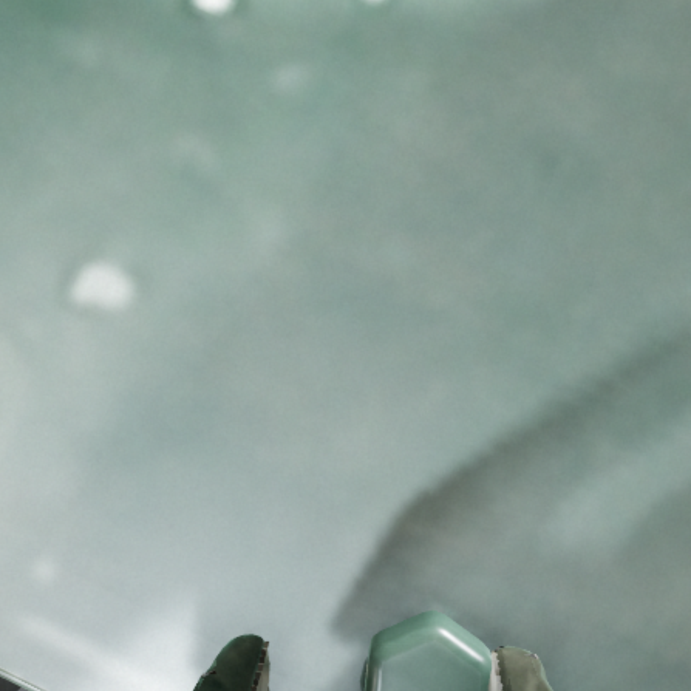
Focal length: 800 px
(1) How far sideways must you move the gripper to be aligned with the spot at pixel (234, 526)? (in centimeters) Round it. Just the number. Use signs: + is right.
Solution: -2
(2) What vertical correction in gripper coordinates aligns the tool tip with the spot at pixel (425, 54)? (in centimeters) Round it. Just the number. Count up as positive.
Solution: 6
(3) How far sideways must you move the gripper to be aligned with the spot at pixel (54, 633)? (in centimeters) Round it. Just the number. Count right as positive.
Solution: -4
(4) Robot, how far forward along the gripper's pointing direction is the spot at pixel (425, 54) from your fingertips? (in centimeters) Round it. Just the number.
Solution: 5
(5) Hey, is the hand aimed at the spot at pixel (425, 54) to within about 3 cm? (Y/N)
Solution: N
